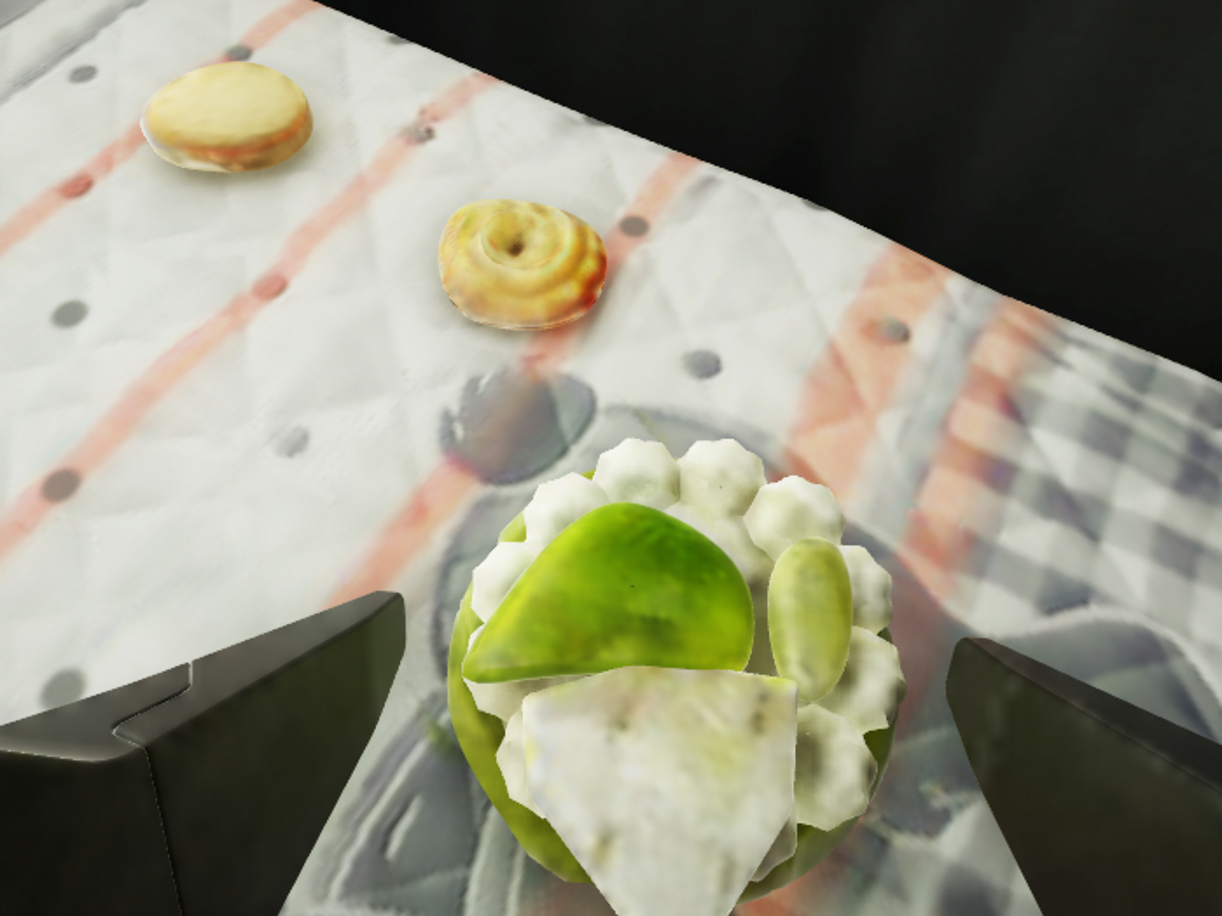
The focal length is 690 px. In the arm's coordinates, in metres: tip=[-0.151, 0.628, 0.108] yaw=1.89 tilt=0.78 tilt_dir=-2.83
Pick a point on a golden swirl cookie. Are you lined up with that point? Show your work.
Golden swirl cookie: at (495, 280)
Going straight down, the gripper lands at: (660, 676)
Offset right in the picture ≈ -0.044 m
Offset up in the picture ≈ 0.088 m
Picture right, in the arm's axes = (cos(yaw), sin(yaw)) = (cos(1.89), sin(1.89)) = (-0.314, 0.949)
Picture up, in the arm's axes = (-sin(yaw), cos(yaw)) = (-0.949, -0.314)
Move = offset right · picture right + offset up · picture up = -0.044 · (-0.314, 0.949) + 0.088 · (-0.949, -0.314) = (-0.070, -0.069) m
Target = tip + move = (-0.151, 0.628) + (-0.070, -0.069) = (-0.221, 0.559) m
Length of the move = √((-0.070)² + (-0.069)²) = 0.098 m
Lined up (within 0.02 m)? 0.098 ≥ 0.02, so no
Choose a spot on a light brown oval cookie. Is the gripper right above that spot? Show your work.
Light brown oval cookie: at (200, 121)
Going straight down, the gripper lands at: (660, 676)
Offset right in the picture ≈ -0.130 m
Offset up in the picture ≈ 0.133 m
Picture right, in the arm's axes = (cos(yaw), sin(yaw)) = (cos(1.89), sin(1.89)) = (-0.314, 0.949)
Picture up, in the arm's axes = (-sin(yaw), cos(yaw)) = (-0.949, -0.314)
Move = offset right · picture right + offset up · picture up = -0.130 · (-0.314, 0.949) + 0.133 · (-0.949, -0.314) = (-0.085, -0.165) m
Target = tip + move = (-0.151, 0.628) + (-0.085, -0.165) = (-0.236, 0.463) m
Length of the move = √((-0.085)² + (-0.165)²) = 0.186 m
Lined up (within 0.02 m)? 0.186 ≥ 0.02, so no
